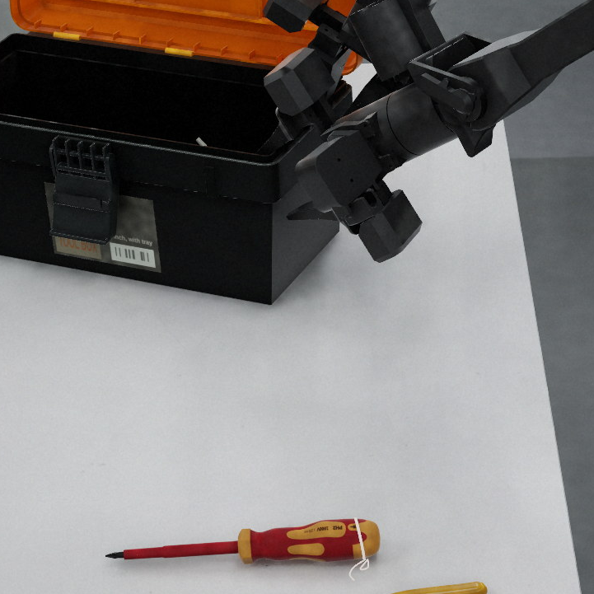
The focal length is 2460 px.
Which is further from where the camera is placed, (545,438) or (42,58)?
(42,58)

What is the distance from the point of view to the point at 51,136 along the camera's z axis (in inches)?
85.51

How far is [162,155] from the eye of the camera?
2129 millimetres

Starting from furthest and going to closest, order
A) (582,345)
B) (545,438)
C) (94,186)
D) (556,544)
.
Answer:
(582,345)
(94,186)
(545,438)
(556,544)

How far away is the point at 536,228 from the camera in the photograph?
12.837 feet

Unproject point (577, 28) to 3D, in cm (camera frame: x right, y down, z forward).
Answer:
(21.3, -20.4, 187.0)

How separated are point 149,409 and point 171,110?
0.384 m

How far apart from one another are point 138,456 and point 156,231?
0.281m

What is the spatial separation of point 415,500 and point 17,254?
21.54 inches

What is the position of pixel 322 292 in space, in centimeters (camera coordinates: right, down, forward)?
(2.3, -0.4, 219.4)

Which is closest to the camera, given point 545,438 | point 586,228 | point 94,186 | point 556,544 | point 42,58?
point 556,544

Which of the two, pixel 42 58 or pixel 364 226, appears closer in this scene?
pixel 364 226

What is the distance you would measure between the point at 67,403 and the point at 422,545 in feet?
1.196

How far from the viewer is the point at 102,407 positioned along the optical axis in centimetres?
204.1

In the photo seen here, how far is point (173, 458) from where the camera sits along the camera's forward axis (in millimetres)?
1968

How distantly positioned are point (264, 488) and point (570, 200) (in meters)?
2.145

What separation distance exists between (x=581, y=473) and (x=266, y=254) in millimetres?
1244

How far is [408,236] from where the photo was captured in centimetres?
208.6

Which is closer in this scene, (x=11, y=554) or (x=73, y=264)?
(x=11, y=554)

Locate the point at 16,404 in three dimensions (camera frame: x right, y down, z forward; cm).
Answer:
(-23.5, 8.9, 205.3)

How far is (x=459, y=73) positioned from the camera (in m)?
1.950

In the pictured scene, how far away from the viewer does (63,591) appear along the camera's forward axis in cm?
181.6

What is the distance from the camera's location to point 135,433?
2003 mm
